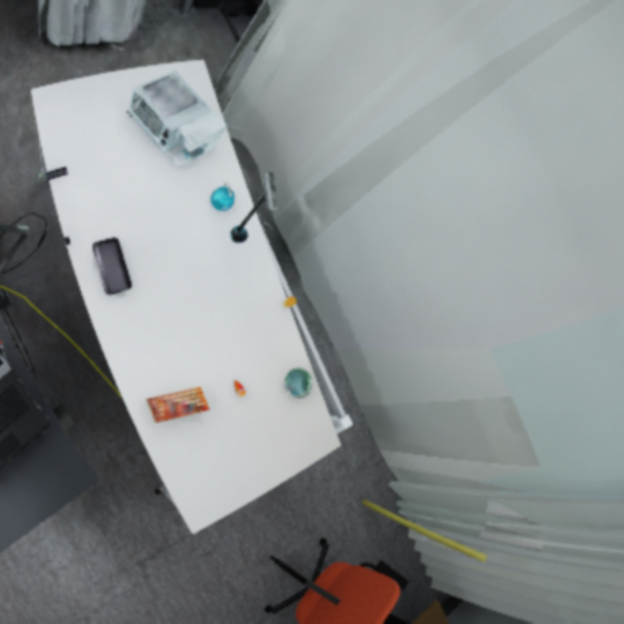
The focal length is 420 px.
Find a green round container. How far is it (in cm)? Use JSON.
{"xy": [298, 379], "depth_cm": 190.4}
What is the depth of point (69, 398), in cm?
203.8
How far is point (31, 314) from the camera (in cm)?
202.2
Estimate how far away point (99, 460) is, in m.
2.044
